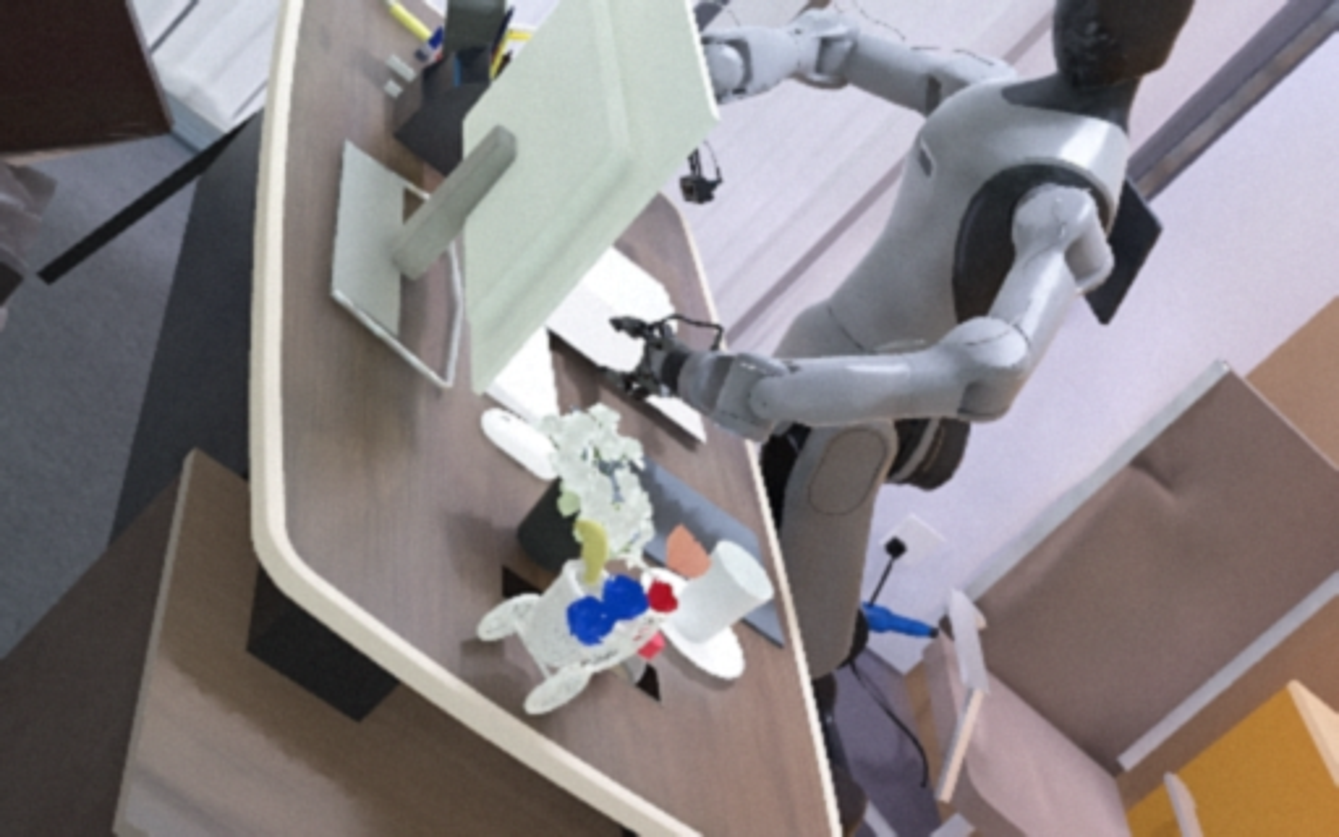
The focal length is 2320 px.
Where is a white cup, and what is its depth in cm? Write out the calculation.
Location: (715, 597)
Endpoints: (680, 635), (755, 559)
Size in pixels = √((755 - 680)² + (635 - 559)²) = 107 px
True size ≈ 12.9 cm
Depth = focal length · true size / size in pixels = 2320 · 12.9 / 107 = 279.7 cm
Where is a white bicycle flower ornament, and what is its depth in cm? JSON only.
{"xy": [608, 610], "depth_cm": 223.2}
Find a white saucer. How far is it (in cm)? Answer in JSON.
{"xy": [717, 652], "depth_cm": 273.4}
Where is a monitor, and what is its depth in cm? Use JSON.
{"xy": [574, 173], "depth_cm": 255.7}
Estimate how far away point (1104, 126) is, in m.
3.262
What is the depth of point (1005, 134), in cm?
324.3
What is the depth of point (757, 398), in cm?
284.6
